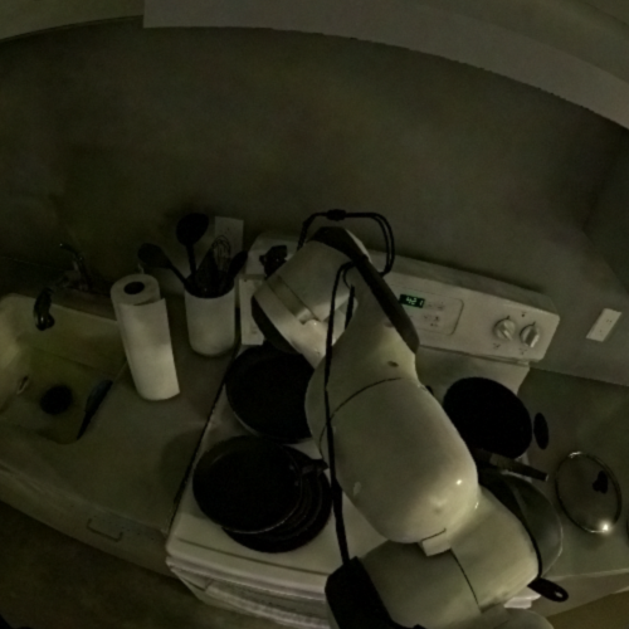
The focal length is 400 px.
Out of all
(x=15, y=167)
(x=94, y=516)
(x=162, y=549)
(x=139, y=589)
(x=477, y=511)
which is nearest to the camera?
(x=477, y=511)

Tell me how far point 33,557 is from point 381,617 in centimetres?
172.3

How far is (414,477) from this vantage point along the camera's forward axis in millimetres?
244

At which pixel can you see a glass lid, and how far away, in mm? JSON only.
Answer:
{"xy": [596, 501], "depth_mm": 713}

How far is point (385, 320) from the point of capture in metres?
0.376

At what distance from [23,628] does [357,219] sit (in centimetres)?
92.0

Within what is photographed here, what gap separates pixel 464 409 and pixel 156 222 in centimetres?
91.1

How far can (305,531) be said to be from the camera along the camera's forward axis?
678 millimetres

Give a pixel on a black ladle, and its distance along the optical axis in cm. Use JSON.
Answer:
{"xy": [191, 227], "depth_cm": 86.8}

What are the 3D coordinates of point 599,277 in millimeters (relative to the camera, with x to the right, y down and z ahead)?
(746, -93, 851)

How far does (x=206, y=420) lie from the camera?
81.8cm

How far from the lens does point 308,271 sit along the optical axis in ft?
1.658

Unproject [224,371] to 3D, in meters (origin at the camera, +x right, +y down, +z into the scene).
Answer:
(-0.214, 0.137, 0.926)

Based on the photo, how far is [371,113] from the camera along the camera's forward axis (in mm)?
718

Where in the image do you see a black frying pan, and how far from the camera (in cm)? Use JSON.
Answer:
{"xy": [248, 477], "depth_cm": 72.2}

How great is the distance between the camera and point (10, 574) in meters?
1.038

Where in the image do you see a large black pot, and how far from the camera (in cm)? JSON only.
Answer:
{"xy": [463, 389], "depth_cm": 88.6}

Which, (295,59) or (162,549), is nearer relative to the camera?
(295,59)

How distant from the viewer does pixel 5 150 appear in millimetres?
849

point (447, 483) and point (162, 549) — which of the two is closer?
point (447, 483)

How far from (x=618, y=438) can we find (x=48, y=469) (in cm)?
146.9

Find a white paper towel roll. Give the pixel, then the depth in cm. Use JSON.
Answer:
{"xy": [131, 305], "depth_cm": 64.0}
